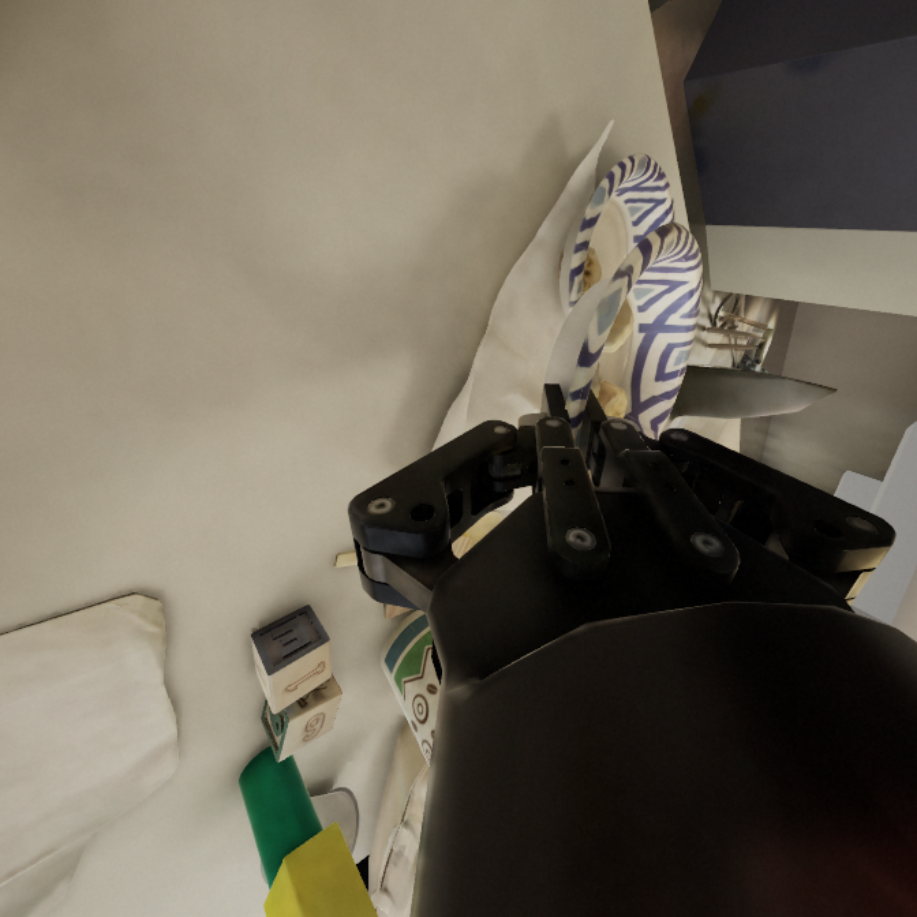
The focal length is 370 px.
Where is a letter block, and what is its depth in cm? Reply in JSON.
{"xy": [292, 637], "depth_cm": 19.9}
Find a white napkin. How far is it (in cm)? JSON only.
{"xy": [33, 891], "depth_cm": 16.2}
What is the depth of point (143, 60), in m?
0.110
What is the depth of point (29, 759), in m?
0.145
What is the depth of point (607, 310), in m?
0.136
